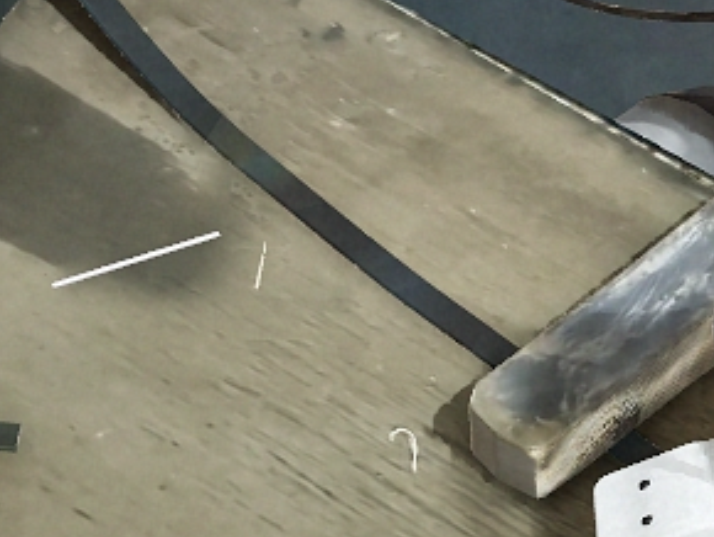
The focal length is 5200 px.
Say the depth of the whitish-grey rectangular block at pixel column 611, row 375. I need it in metres.
2.29 metres
Need depth of the point at column 131, row 210 from the camera. I need it in metres.
2.43 metres
what depth is the point at column 267, row 311 at
I need it in metres.
2.38 metres
Between the whitish-grey rectangular block at pixel column 611, row 375 and the point at column 267, row 311, what's the distance? I need it in metres.
0.18 metres
Along the viewing direction, how far away is the point at column 525, row 171? I need it in metres.
2.43 metres
the depth at the point at column 382, row 114? I need it in metres.
2.46 metres
